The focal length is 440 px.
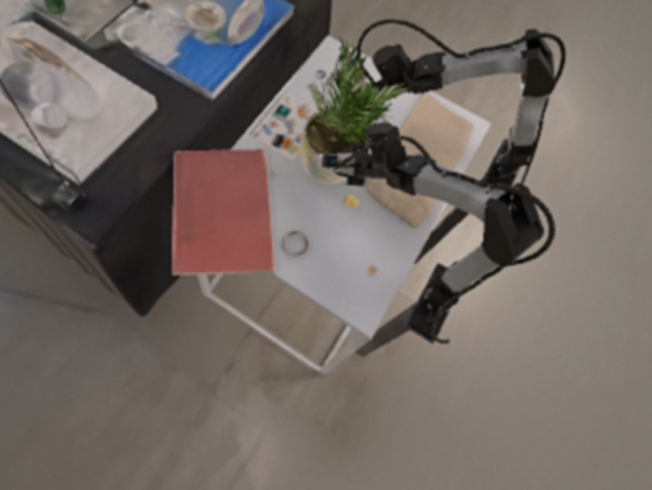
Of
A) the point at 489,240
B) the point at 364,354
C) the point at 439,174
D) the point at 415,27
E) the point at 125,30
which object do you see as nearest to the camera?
the point at 489,240

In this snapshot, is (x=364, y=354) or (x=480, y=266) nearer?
(x=480, y=266)

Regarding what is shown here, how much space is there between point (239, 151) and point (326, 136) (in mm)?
262

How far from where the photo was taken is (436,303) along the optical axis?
114.0 cm

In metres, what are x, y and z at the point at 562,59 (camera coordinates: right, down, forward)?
(0.536, -0.423, 1.057)

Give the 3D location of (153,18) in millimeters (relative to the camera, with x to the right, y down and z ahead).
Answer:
(-571, -747, 1400)

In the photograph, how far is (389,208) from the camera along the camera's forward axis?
1271 millimetres

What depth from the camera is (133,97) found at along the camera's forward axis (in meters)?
1.248

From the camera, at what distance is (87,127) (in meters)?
1.183

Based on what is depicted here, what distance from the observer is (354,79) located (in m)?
1.075

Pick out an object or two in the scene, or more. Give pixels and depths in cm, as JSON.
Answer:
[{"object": "dark grey block", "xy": [67, 190], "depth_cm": 110.5}, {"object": "red notebook", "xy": [221, 205], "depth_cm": 117.4}, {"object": "white rectangular slab", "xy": [40, 74], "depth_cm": 107.2}, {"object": "green plant", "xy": [331, 135], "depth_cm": 118.4}]

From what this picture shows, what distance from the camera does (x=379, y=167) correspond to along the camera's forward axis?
3.333 ft

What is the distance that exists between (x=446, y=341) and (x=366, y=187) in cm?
48.0

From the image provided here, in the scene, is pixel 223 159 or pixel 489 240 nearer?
pixel 489 240

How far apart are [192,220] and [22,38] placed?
0.677 m

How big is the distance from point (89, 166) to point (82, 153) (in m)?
0.038

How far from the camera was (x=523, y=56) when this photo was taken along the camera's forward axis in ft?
3.311

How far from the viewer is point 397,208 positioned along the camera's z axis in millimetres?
1262
